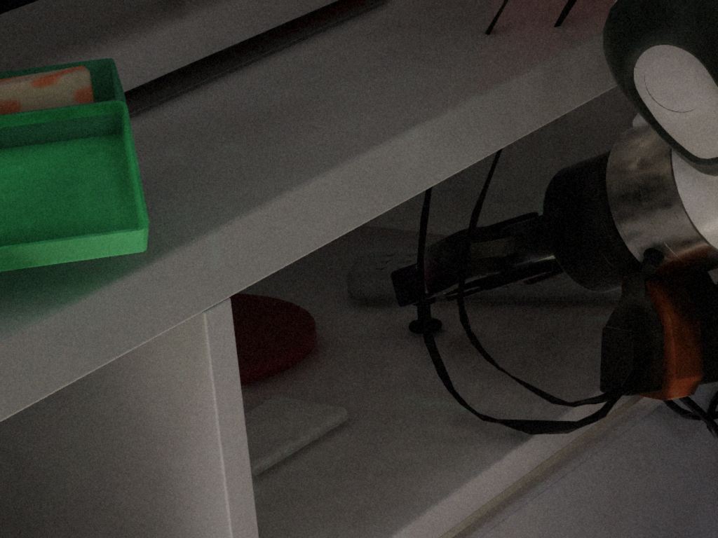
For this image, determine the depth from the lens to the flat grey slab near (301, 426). approx. 5.0 feet
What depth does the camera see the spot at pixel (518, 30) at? approx. 5.0 feet
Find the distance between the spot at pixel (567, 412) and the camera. approx. 5.0 feet
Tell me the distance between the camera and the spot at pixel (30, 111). approx. 3.9 feet
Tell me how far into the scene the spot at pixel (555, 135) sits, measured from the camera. approx. 5.7 feet
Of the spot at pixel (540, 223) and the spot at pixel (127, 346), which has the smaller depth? the spot at pixel (127, 346)
